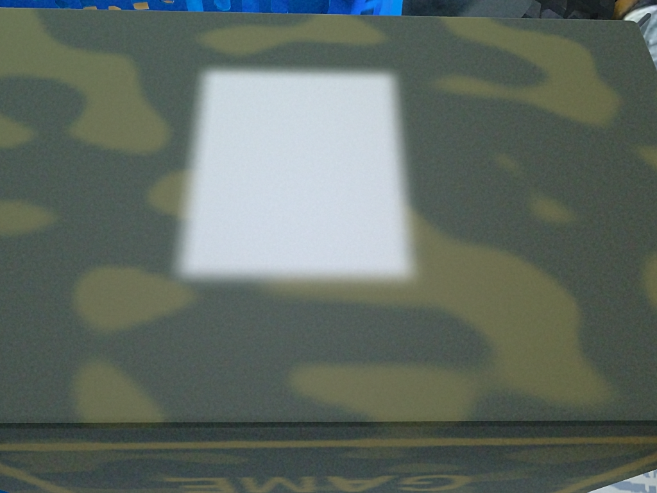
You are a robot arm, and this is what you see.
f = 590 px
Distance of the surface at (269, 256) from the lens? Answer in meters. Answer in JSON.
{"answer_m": 0.042}
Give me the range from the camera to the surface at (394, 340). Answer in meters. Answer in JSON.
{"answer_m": 0.039}
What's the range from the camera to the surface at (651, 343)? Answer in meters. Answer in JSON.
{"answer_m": 0.040}
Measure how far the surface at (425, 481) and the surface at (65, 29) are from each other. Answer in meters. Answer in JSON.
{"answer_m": 0.053}
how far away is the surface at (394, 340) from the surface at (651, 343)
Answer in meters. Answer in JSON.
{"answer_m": 0.017}
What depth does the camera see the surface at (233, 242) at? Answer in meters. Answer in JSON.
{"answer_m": 0.042}
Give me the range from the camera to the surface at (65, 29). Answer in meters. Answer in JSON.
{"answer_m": 0.053}
